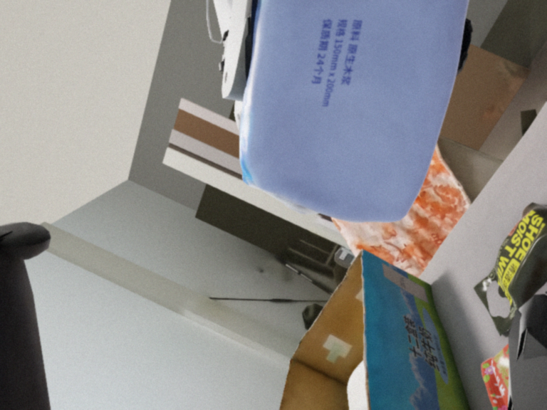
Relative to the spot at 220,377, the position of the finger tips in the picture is higher.
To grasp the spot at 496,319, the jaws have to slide right.
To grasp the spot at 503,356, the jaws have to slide right.
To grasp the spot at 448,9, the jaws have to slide right.
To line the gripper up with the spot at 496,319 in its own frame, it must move 15.5 cm down.
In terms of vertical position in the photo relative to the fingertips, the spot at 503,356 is further down.
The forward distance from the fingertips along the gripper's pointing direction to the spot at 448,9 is 5.1 cm.
